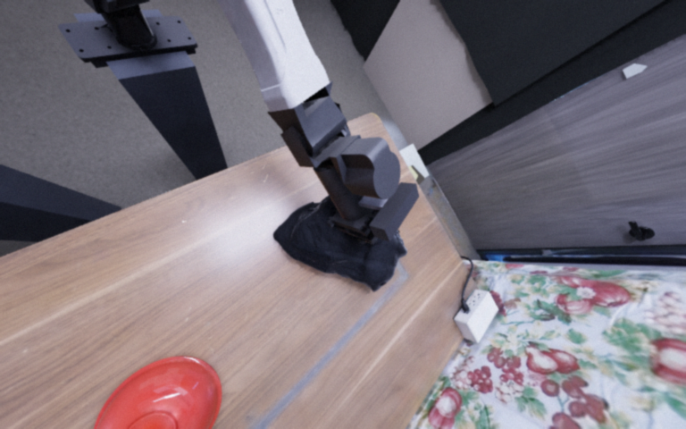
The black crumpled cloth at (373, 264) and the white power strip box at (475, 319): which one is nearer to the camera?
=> black crumpled cloth
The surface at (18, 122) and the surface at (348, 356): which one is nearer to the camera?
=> surface at (348, 356)
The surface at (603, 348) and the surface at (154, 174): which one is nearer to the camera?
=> surface at (603, 348)
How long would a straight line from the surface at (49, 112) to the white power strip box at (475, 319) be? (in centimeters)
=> 201.0
